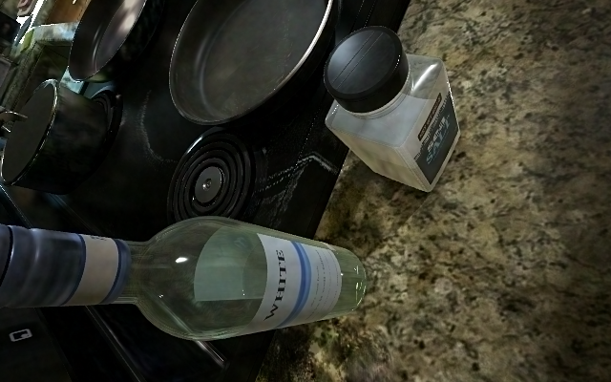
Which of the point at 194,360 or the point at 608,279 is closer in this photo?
the point at 608,279

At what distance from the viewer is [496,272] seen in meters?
0.270

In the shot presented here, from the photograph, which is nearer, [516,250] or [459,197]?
[516,250]

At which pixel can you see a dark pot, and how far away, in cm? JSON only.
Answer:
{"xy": [72, 143], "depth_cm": 54.9}

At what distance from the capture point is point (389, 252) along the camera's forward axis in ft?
1.059

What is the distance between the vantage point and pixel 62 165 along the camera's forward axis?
55.1 centimetres

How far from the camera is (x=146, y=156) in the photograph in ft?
1.732

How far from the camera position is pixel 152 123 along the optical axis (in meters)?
0.548

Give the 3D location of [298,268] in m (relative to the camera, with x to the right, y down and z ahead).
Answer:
(-0.005, 0.055, 0.213)

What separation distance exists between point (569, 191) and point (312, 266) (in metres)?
0.229

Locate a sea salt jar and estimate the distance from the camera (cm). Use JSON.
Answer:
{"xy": [416, 152], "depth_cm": 23.7}

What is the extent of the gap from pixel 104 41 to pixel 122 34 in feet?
0.291

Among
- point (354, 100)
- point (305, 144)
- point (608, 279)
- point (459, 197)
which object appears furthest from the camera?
point (305, 144)

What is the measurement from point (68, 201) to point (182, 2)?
47.5cm

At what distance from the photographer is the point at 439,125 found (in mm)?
251

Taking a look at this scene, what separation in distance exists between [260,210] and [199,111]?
18.8 cm

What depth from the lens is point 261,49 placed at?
42.2 centimetres

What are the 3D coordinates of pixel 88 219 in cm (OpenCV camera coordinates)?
(-41.0, 5.3, 57.3)

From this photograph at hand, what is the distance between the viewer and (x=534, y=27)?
308mm

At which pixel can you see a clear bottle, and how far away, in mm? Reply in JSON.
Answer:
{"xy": [294, 284], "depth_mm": 206}
